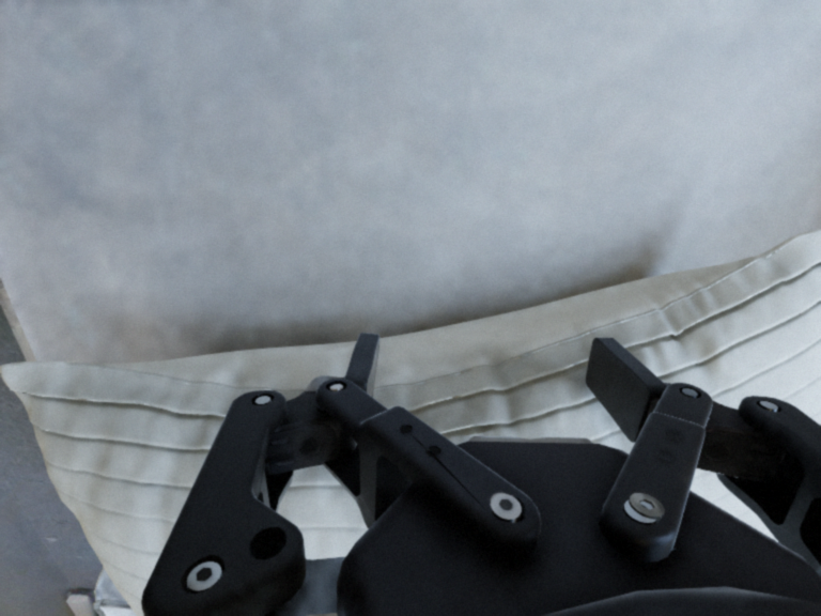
Q1. Relative to the hand, does the spot at pixel x=14, y=308 fall on the left or right?
A1. Left.

Q2. What lateral correction lines the TCP up with the spot at pixel x=380, y=277?
A2. 0.046 m to the left.

Q3. Tell me the along-axis distance from the gripper's tips to the spot at pixel x=14, y=308.
A3. 0.085 m.

Q4. Estimate how far the spot at pixel x=123, y=299 sits to the left or right of the gripper tips.
A4. 0.197 m to the left.

Q5. On the wrist camera, does the arm need to shift up or down to be pointed dead at the spot at pixel x=380, y=277?
A5. Up.

Q6. How far does the TCP still need to travel forward to reach the level of the spot at pixel x=123, y=299?
A6. 0.065 m.

